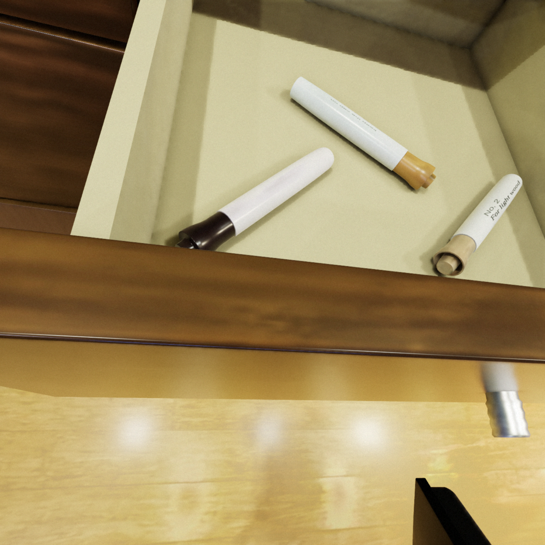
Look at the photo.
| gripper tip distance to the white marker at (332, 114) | 9.0 in. |
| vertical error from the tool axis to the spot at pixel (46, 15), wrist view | Up by 8.1 in. |
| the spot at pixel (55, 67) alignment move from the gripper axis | Left by 6.0 in, then up by 7.4 in. |
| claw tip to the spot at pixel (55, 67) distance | 12.2 in. |
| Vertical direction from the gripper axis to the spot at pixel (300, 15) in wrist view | Up. |
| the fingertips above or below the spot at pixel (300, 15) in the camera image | Below. |
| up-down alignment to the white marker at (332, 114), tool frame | Up by 5.7 in. |
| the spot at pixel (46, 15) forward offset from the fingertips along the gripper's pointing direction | 6.4 in. |
